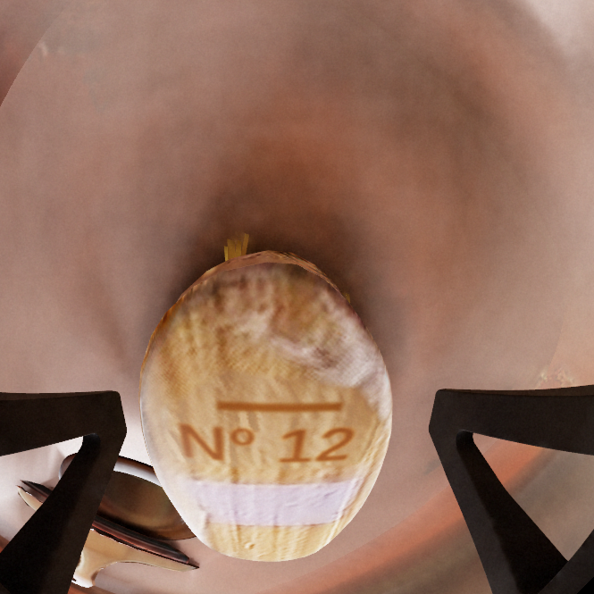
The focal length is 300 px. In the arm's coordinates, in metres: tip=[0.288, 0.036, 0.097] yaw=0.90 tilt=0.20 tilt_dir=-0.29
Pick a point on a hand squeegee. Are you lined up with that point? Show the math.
Hand squeegee: at (98, 555)
Where the gripper would land: (275, 393)
Offset right in the image: about -0.111 m
Offset up in the image: about -0.142 m
Image right, in the arm's axes = (cos(yaw), sin(yaw)) = (cos(0.90), sin(0.90)) = (0.622, 0.783)
Image up, in the arm's axes = (-sin(yaw), cos(yaw)) = (-0.783, 0.622)
Move = offset right * image right + offset up * image up = -0.111 * (0.622, 0.783) + (-0.142) * (-0.783, 0.622) = (0.042, -0.175) m
New position = tip + move = (0.288, 0.036) + (0.042, -0.175) = (0.330, -0.139) m
Length of the move = sqrt(0.042^2 + (-0.175)^2) = 0.180 m
Lined up (within 0.02 m)? 0.180 >= 0.02, so no
